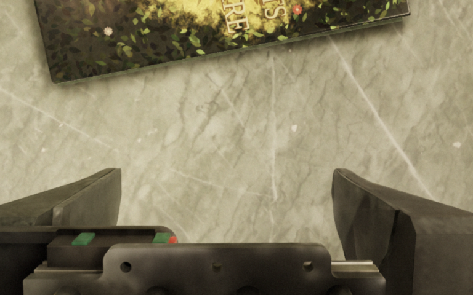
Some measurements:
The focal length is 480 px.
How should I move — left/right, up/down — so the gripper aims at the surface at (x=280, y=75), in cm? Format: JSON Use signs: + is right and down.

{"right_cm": 3.1, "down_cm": -5.3}

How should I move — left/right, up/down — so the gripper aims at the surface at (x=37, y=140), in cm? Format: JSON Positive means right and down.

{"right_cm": -11.5, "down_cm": -1.5}

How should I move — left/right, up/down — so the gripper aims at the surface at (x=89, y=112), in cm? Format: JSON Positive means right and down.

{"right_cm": -8.5, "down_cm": -3.1}

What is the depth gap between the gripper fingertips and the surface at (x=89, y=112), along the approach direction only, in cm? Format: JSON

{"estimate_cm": 9.3}

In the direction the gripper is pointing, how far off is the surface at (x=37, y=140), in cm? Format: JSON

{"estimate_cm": 8.8}

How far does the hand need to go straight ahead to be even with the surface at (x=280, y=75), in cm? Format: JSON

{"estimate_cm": 10.7}

